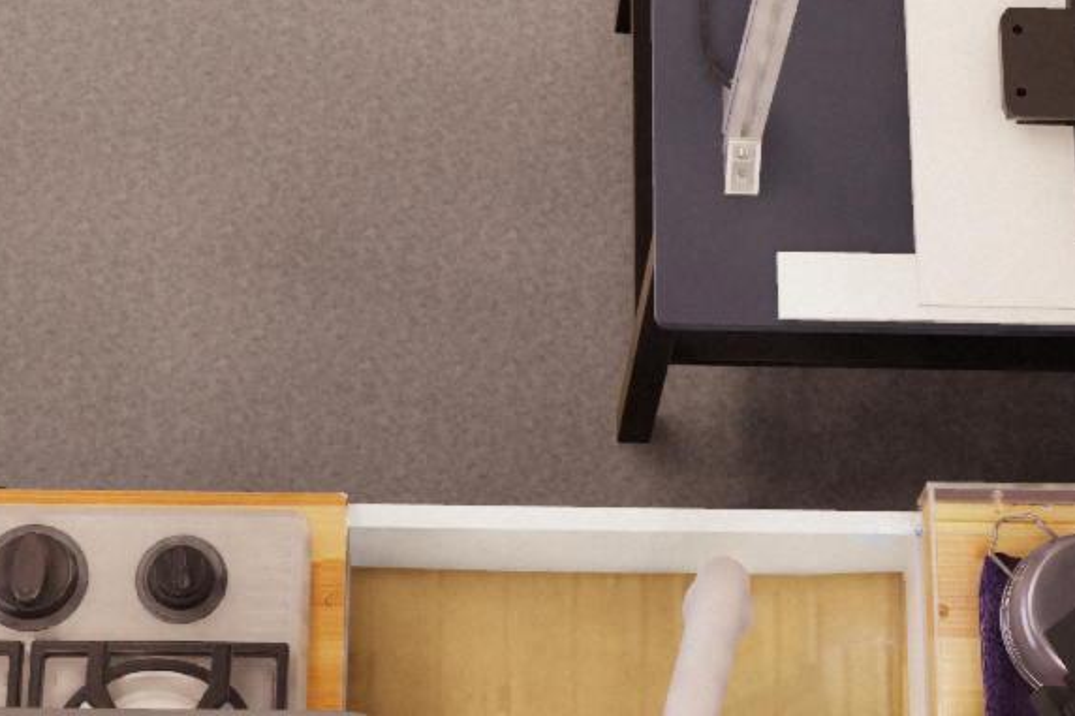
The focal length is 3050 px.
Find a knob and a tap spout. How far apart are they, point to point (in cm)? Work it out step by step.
Knob: pixel (31, 589), depth: about 161.0 cm
Tap spout: pixel (707, 632), depth: about 140.8 cm
Gap in the image plane: about 35.2 cm
Depth gap = 161.0 - 140.8 = 20.2 cm
Straight-line distance = sqrt(gap in the image plane^2 + depth gap^2) = sqrt(35.2^2 + 20.2^2) = 40.6 cm
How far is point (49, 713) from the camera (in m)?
1.093
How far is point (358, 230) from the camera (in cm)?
230.0
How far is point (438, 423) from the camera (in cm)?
225.0
